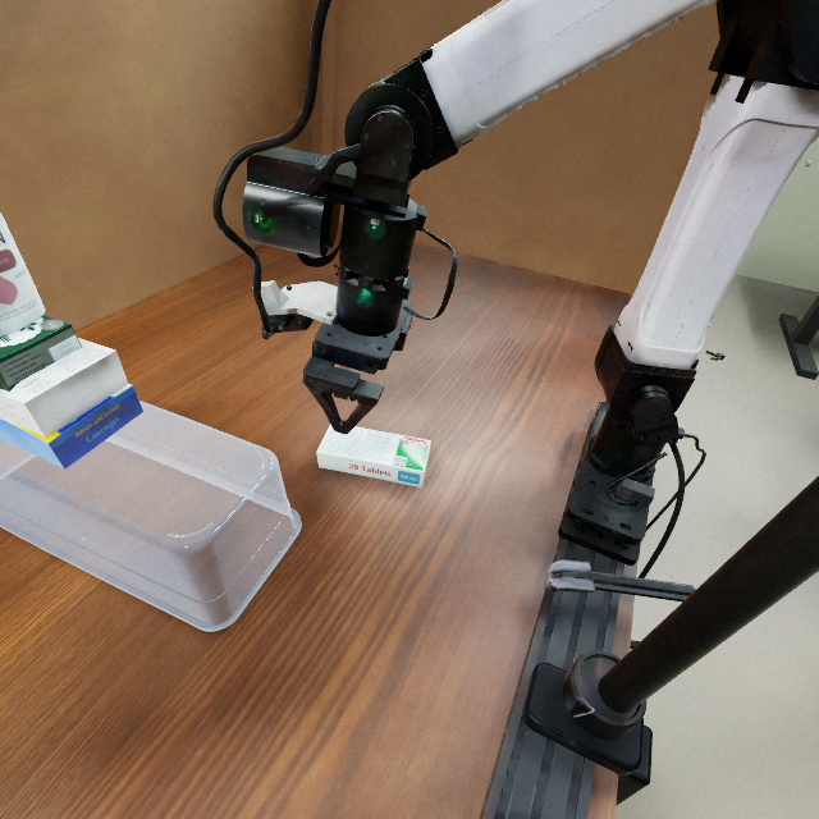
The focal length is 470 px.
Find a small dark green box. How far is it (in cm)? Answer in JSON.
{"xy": [41, 344], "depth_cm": 35.8}
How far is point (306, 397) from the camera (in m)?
0.63
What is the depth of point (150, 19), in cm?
64.0
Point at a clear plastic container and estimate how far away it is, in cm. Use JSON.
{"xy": [146, 525], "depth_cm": 34.6}
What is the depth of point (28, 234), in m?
0.61
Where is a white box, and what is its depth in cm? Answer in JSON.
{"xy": [384, 463], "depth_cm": 50.8}
